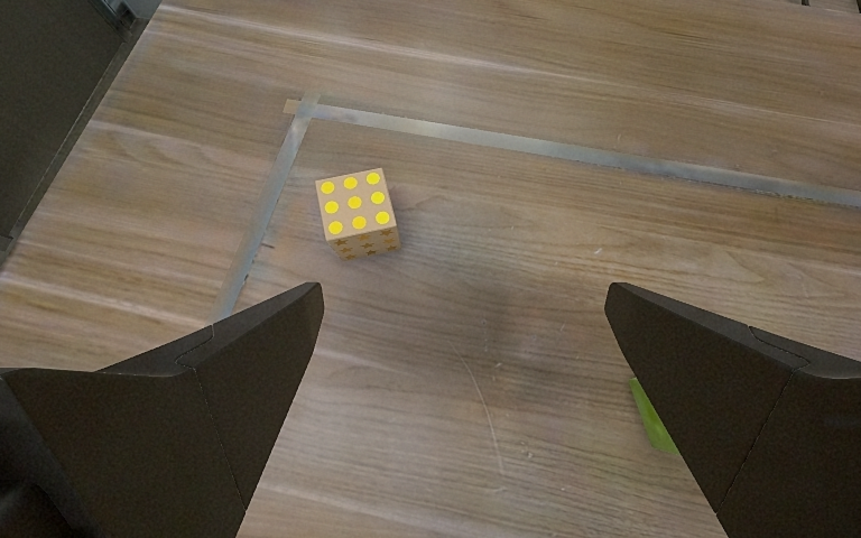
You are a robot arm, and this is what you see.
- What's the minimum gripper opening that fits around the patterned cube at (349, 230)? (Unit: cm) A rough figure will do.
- 6 centimetres
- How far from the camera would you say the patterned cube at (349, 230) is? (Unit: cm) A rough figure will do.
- 28 centimetres
